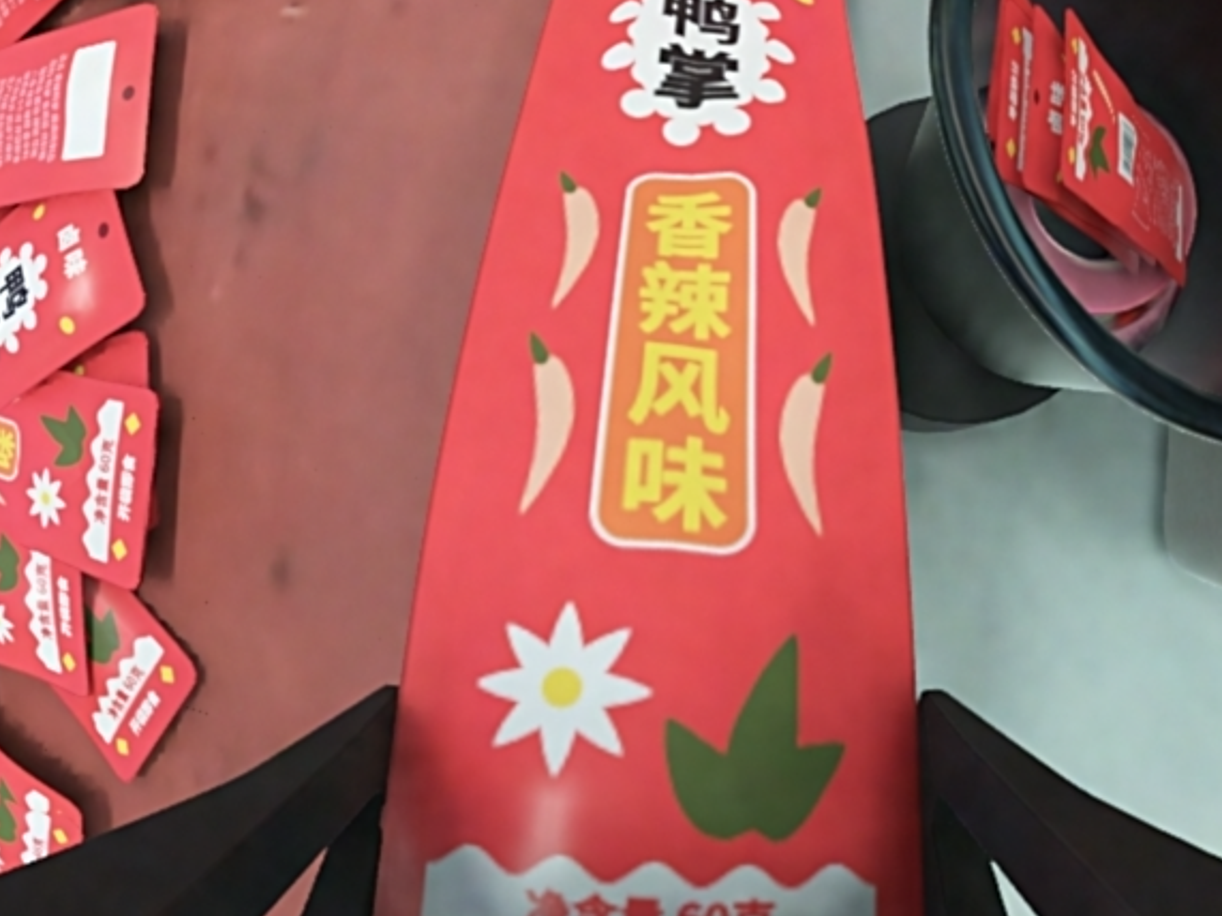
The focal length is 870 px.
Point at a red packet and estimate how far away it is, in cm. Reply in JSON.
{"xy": [649, 775], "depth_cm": 9.1}
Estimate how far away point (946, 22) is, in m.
0.25
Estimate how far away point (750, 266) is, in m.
0.14
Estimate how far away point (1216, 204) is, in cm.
46.1
